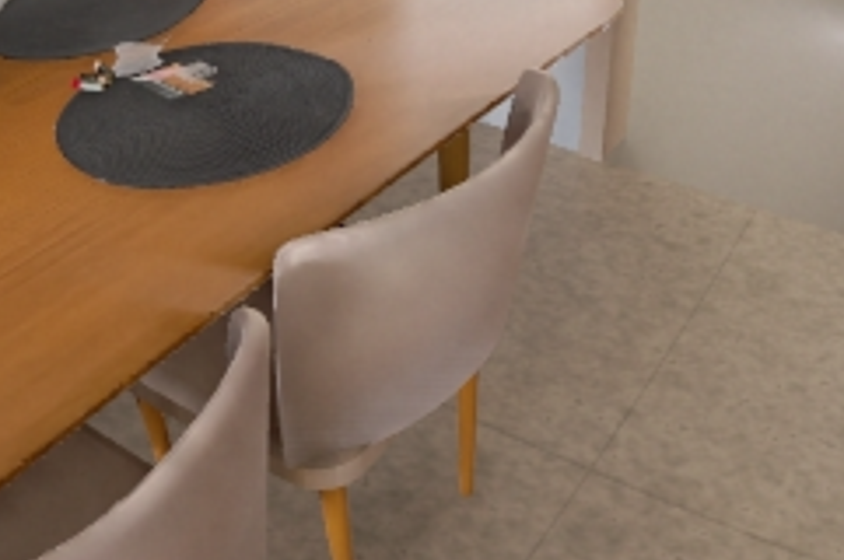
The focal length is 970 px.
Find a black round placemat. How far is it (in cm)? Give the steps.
Location: (208, 127)
Opposite edges: (56, 139), (353, 89)
Size in pixels = √((353 - 56)² + (139 - 89)²) = 301 px
True size ≈ 39.0 cm
Depth = focal length · true size / size in pixels = 970 · 39.0 / 301 = 125.7 cm
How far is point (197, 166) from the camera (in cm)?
110.8
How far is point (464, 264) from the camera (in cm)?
108.2
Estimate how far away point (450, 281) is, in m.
1.078
